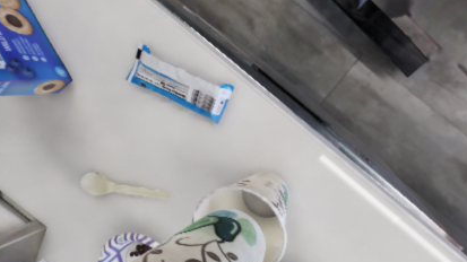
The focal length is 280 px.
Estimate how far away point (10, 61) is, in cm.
34.0
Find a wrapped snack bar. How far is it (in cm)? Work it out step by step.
Pixel: (146, 64)
Opposite edges: (134, 62), (226, 105)
Apparent size = √((226 - 134)² + (105 - 62)²) = 102 px
Actual size ≈ 13.3 cm
Depth = focal length × actual size / apparent size = 280 × 13.3 / 102 = 36.5 cm
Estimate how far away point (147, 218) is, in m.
0.422
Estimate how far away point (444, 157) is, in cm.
104.2
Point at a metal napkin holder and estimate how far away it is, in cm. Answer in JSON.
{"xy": [23, 250], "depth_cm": 47.1}
